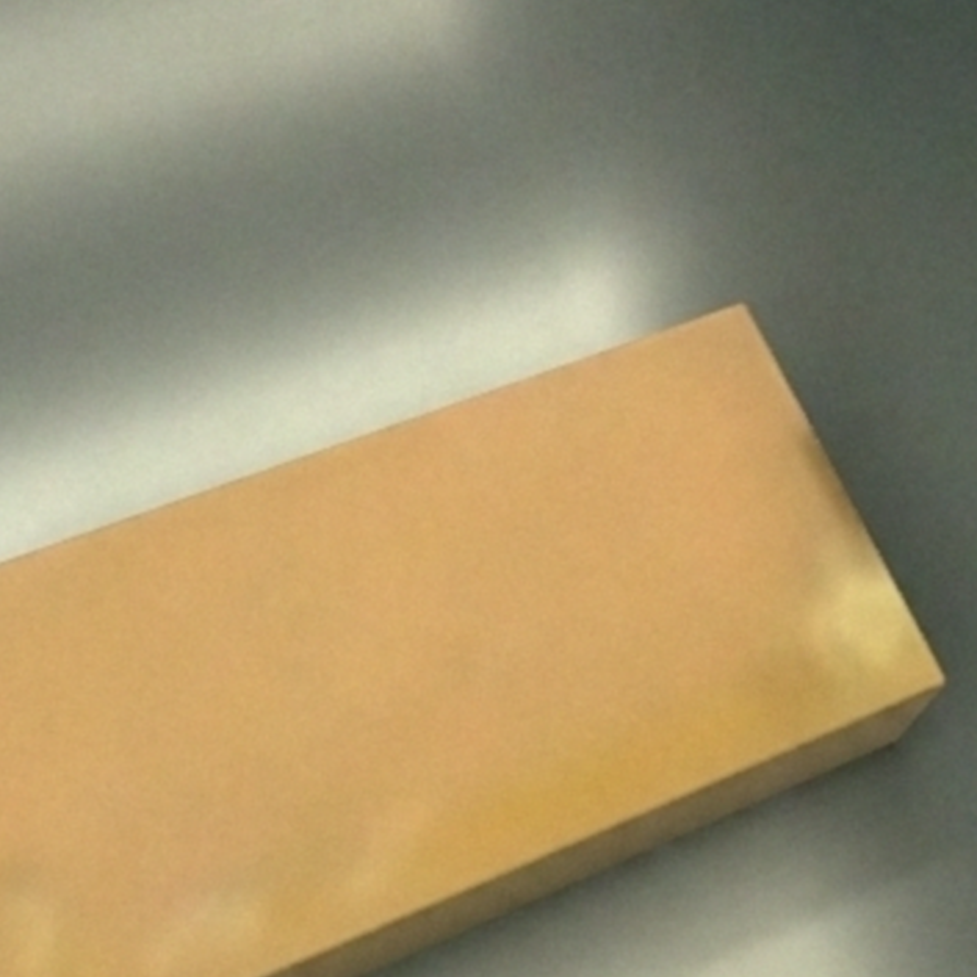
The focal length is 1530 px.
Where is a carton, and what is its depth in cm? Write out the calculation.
Pixel: (261, 726)
Edge pixels: (324, 450), (489, 918)
Size in pixels = √((489 - 324)² + (918 - 450)²) = 496 px
True size ≈ 9.4 cm
Depth = focal length × true size / size in pixels = 1530 × 9.4 / 496 = 29.0 cm
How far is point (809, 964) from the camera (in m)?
0.307
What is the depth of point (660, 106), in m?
0.405
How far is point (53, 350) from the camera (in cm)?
36.3
